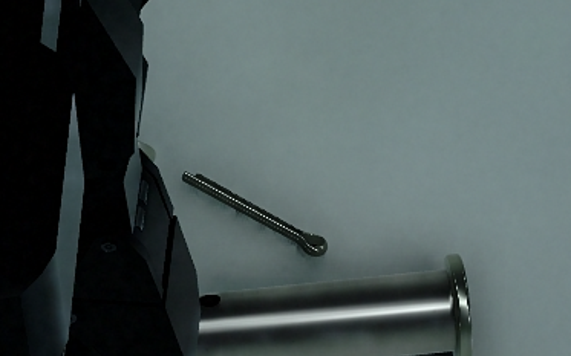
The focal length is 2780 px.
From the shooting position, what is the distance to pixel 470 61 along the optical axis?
694 mm

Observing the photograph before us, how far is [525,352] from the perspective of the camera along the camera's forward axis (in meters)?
0.67

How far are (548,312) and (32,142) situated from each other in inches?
10.67

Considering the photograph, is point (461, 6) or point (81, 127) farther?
point (461, 6)

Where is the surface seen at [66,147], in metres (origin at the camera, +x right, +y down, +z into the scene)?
(-0.033, -0.005, 0.421)

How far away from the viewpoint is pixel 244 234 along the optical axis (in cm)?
67.7

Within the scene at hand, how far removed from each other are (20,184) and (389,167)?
0.27 m

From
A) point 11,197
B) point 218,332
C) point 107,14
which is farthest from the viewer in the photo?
point 218,332

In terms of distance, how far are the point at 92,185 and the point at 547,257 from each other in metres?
0.17

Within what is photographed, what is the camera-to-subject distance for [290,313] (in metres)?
0.65

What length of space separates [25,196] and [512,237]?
278mm

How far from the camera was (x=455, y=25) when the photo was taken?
698 millimetres

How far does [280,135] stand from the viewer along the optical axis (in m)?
0.69

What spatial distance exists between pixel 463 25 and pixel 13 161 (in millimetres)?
293

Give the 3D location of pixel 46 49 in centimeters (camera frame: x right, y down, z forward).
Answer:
(-3.7, -2.0, 43.2)

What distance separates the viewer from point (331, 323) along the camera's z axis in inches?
25.39

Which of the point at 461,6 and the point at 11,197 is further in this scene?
the point at 461,6

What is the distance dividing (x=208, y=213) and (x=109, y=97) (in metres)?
0.19

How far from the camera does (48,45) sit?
443 mm

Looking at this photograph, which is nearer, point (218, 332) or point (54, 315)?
point (54, 315)

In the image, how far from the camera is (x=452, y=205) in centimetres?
68.0

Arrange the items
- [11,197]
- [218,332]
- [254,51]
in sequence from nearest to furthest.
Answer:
[11,197]
[218,332]
[254,51]

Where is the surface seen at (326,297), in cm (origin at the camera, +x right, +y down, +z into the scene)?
(1.0, 2.8, 64.7)
